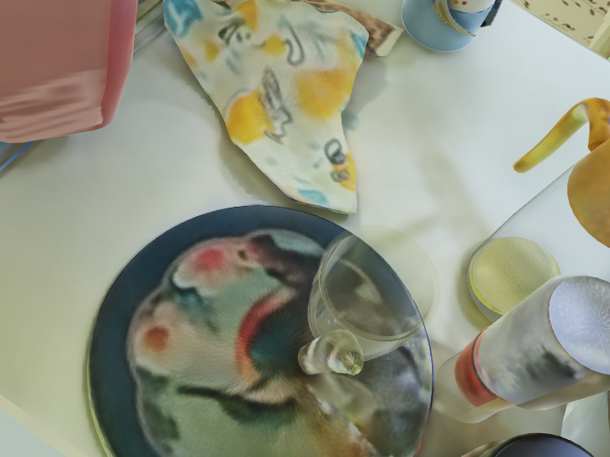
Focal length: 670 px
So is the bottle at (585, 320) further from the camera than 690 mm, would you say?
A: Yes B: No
B: No
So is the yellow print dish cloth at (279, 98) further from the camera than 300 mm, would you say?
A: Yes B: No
A: Yes
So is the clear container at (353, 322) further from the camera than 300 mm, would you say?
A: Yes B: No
A: Yes
